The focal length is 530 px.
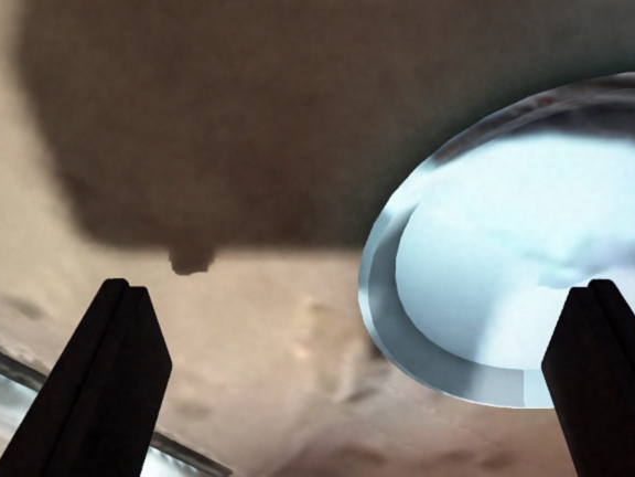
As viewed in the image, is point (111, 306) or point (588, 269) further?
point (588, 269)

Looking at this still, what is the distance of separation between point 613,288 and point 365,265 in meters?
0.043

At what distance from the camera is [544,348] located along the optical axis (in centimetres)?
12.6

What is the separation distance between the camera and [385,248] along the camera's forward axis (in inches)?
4.03

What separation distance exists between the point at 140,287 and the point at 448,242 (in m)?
0.059

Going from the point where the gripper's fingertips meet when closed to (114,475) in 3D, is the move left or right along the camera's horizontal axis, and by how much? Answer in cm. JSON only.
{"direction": "left", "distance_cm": 3.7}

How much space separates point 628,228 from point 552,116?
0.104 ft

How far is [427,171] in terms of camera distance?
88 millimetres

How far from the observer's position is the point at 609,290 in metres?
0.084

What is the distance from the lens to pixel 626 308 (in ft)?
0.267

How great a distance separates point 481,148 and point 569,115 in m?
0.015

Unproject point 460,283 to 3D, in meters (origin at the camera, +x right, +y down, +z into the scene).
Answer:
(0.031, 0.010, 0.113)

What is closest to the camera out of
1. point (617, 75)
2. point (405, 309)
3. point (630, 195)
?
point (617, 75)

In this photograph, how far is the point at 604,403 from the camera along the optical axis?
7.5cm

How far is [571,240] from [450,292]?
27mm

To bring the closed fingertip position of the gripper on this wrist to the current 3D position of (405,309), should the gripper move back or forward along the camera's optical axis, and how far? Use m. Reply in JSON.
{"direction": "forward", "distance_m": 0.023}

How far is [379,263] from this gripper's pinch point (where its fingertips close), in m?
0.015

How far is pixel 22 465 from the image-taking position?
0.217ft

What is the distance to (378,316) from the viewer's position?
113 millimetres

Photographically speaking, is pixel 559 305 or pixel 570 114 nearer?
pixel 570 114

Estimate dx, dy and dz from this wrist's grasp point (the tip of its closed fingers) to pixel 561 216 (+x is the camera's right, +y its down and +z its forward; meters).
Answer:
(0.040, -0.020, 0.005)

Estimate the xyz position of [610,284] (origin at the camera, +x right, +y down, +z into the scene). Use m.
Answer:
(0.049, 0.008, 0.085)

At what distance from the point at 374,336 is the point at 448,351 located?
0.024m

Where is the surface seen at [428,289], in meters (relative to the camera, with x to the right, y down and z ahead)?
(0.024, 0.011, 0.115)

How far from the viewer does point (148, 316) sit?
9.1 cm

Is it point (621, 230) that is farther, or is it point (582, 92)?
point (621, 230)

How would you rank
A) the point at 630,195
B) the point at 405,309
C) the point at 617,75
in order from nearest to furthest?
the point at 617,75 → the point at 630,195 → the point at 405,309
